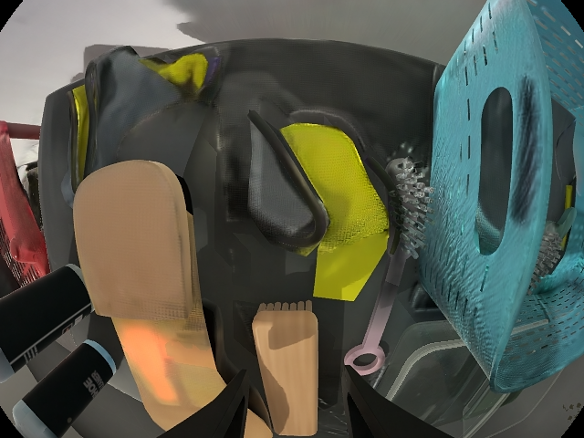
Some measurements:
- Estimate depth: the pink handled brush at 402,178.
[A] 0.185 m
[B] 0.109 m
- [B]
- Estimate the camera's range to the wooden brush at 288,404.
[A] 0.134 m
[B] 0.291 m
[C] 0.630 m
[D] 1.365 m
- [A]
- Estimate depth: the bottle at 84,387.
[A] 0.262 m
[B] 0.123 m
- [B]
